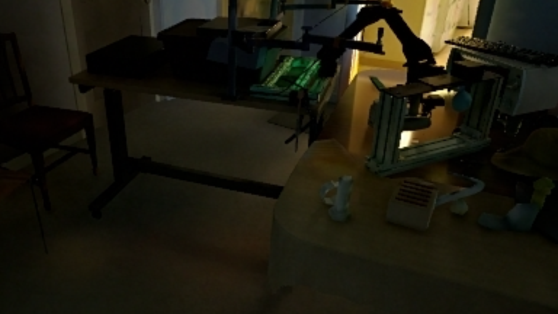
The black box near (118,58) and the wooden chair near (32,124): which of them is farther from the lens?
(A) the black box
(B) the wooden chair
B

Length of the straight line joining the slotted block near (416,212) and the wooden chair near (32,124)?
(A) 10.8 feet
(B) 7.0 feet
B

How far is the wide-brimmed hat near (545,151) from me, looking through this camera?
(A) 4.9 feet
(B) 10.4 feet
A

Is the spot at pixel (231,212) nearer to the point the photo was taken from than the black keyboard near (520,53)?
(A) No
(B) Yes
A

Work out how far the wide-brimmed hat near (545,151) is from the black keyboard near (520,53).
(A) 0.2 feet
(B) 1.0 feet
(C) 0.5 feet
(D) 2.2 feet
D

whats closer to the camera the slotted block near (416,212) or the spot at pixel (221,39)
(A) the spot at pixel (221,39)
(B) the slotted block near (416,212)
B

